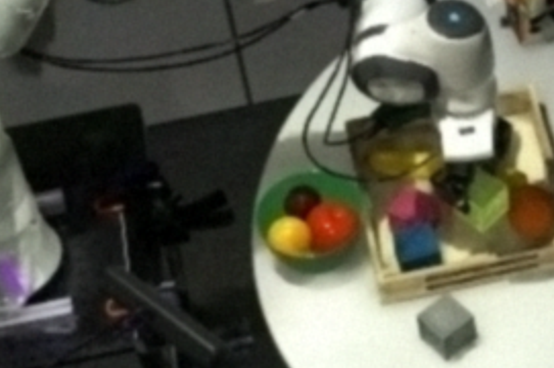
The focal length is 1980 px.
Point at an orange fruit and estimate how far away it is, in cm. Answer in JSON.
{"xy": [538, 219], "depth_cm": 270.8}
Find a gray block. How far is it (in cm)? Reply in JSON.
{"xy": [440, 324], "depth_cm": 261.0}
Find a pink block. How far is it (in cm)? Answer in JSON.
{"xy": [422, 207], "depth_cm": 274.5}
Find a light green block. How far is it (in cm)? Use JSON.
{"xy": [489, 205], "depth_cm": 265.2}
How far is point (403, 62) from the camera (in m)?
2.430
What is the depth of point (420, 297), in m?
2.705
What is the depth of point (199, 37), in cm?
381.6
